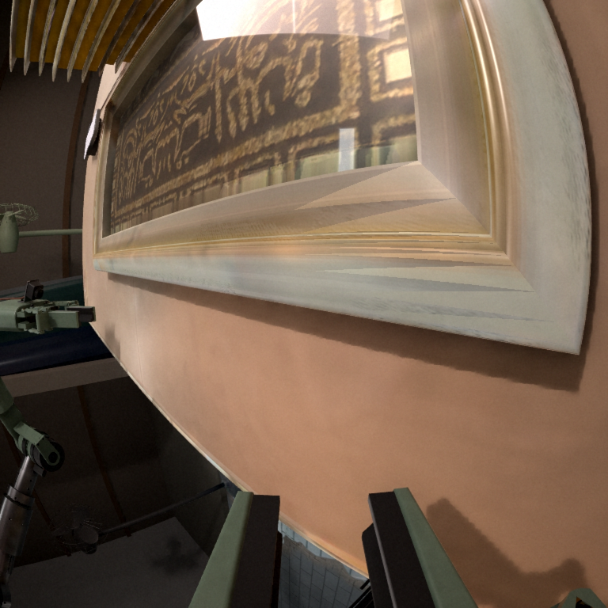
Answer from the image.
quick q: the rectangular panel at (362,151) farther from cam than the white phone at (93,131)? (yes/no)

No

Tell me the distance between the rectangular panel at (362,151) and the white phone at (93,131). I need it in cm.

64.2

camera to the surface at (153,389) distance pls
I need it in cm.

30.9

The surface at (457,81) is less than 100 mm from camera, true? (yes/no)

Yes

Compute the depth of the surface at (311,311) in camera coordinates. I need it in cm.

13.4

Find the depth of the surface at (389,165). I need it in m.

0.083

